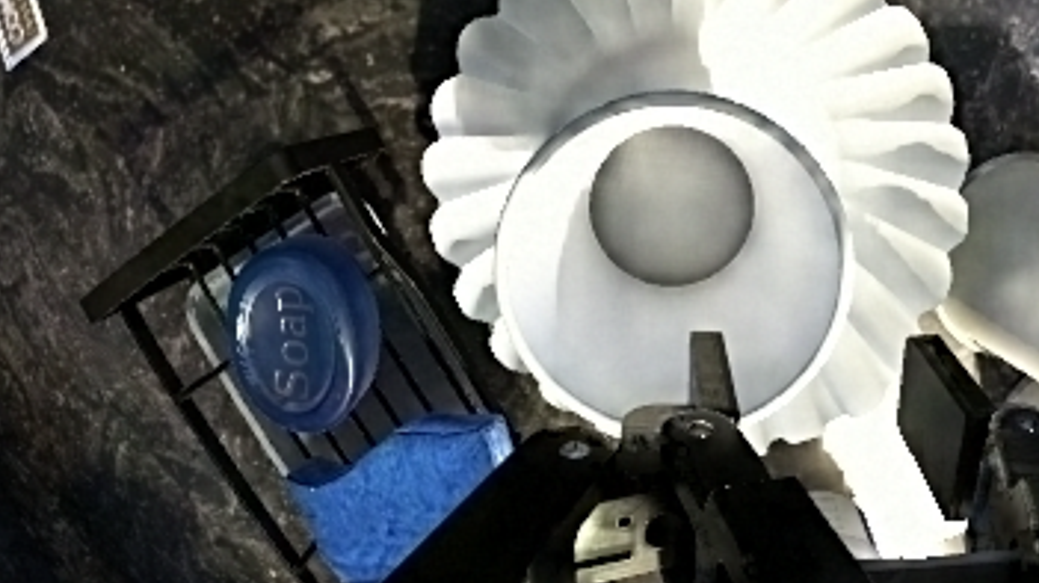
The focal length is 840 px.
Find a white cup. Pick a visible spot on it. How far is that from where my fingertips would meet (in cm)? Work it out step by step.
Where the fingertips would meet: at (808, 373), depth ≈ 17.0 cm
White cup: at (626, 232), depth ≈ 30.4 cm
Forward = object depth - fingertip depth = 30.4 - 17.0 = 13.4 cm
Right of the fingertips ≈ -3.9 cm
Down from the fingertips ≈ -3.8 cm
Straight-line distance = √(forward² + right² + down²) = √(13.4² + (-3.9)² + (-3.8)²) = 14.5 cm
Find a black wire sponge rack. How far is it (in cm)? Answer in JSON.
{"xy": [185, 261], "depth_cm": 30.8}
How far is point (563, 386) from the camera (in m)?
0.213
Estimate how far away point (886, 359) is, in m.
0.287
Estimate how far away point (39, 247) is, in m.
0.350
